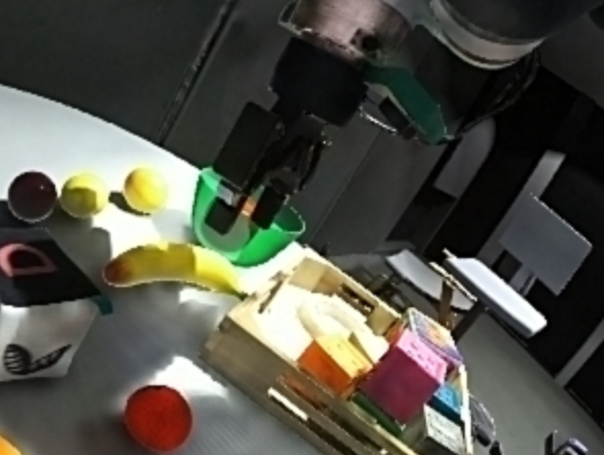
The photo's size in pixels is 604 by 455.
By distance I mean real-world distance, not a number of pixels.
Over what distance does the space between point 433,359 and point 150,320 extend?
258 millimetres

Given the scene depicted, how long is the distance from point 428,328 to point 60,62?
3.186ft

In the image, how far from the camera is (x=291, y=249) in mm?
812

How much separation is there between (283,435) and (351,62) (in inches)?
11.96

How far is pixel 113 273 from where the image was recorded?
407 mm

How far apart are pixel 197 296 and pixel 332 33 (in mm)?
301

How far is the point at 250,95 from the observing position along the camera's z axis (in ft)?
5.278

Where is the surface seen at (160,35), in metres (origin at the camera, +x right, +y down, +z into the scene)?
(-0.348, -0.516, 1.205)

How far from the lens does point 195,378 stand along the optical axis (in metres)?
0.389

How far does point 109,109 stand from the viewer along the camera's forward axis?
121.8cm

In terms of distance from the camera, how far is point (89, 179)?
1.608 feet

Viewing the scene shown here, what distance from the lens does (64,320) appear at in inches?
10.29

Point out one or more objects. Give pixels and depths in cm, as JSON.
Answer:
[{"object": "yellow banana", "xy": [191, 265], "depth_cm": 49.4}, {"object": "small red fruit", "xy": [146, 415], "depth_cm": 27.8}, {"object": "swivel chair", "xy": [500, 296], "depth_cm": 192.7}, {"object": "wooden tray", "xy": [250, 367], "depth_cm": 40.2}, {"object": "pink block", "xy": [420, 367], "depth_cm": 39.0}]

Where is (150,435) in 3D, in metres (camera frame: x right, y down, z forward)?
(-0.090, 0.130, 0.276)

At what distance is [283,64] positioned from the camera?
0.370 m
